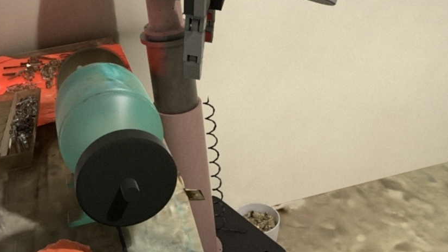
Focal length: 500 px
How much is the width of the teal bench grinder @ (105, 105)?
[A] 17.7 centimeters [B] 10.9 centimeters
A
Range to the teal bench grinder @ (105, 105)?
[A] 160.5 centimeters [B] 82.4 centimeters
B
